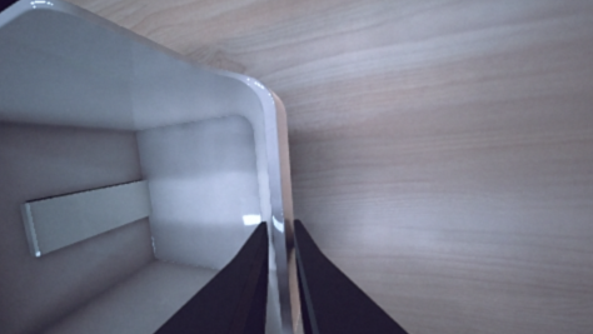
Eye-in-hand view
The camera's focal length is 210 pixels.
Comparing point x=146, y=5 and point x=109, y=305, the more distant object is point x=146, y=5.
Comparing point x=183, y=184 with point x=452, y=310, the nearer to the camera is point x=452, y=310.
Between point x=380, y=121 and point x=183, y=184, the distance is 6.2 inches.
